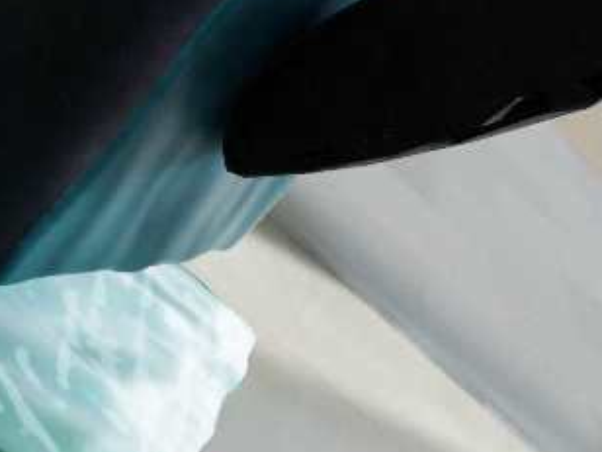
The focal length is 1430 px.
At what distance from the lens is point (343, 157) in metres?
0.140

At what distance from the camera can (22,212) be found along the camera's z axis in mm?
138

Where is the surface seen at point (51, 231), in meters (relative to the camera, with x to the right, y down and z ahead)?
(-0.025, 0.001, 0.140)

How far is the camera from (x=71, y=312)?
18.8 centimetres

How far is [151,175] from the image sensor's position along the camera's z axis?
0.486ft

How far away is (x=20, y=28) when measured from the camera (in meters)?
0.137

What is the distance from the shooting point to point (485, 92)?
0.417 ft

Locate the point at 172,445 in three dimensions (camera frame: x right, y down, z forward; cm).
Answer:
(-1.6, 2.7, 17.7)

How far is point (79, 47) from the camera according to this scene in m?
0.134

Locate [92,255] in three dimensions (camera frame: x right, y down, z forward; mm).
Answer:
(-22, 3, 154)

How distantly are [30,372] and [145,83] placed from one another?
50 mm

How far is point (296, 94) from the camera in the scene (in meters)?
0.142

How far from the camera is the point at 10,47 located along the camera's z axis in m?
0.138
